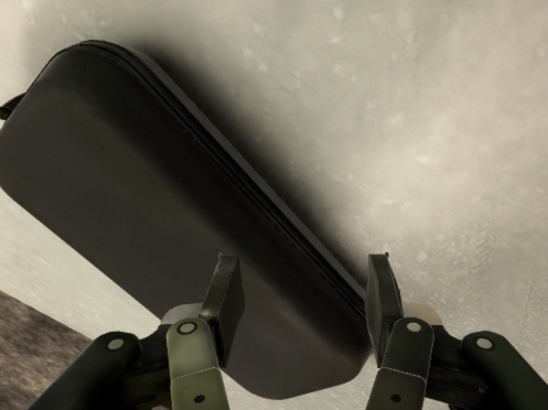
Tell the distance of the fingers tips to the black zip case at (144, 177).

8.4 cm

Is the gripper to the left of the spot at (282, 328) in the image? Write 1 for yes and 0 for no.

0

In the wrist cam view, is the spot at (537, 322) up or down from where the gripper points, and by how much?

Down by 8.2 cm

wrist view, fingers at the spot at (282, 328), up or down?

Down

How far is it, along the gripper's heading, from the fingertips to the spot at (282, 328)?

3.5 cm

What's the horizontal offset of the spot at (537, 322) from the tool tip in this view?

Right by 14.4 cm

